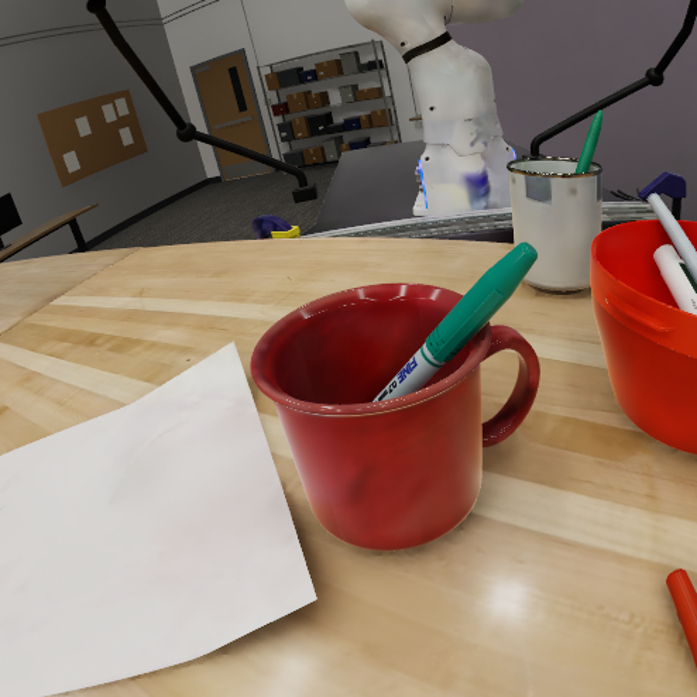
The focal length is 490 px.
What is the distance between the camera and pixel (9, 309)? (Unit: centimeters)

70.6 centimeters.

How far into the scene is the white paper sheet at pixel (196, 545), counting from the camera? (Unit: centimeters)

20.2 centimeters.

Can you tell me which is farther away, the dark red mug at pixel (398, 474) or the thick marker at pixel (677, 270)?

The thick marker.

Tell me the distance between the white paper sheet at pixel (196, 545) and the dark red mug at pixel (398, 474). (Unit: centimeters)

10.8 centimeters.

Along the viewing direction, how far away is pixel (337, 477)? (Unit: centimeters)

16.5 centimeters.

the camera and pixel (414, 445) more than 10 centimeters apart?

Yes.

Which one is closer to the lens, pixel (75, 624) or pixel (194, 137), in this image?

Pixel (75, 624).

